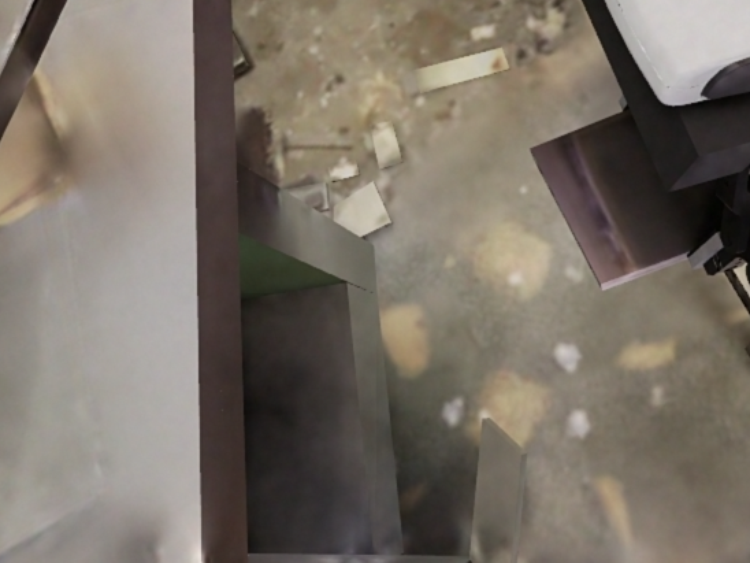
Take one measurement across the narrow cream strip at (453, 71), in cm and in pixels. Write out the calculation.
Physical size ≈ 13.3 cm
Edges: (416, 81), (506, 58)
Apparent size = √((506 − 416)² + (81 − 58)²) = 93 px
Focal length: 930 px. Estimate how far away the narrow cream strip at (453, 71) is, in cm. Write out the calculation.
Depth = focal length × physical size / apparent size = 930 × 13.3 / 93 = 133.0 cm
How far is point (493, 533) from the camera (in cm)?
109.1
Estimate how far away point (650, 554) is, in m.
1.097
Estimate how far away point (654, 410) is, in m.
1.139
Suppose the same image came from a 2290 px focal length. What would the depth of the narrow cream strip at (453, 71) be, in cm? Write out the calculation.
Depth = focal length × physical size / apparent size = 2290 × 13.3 / 93 = 327.5 cm
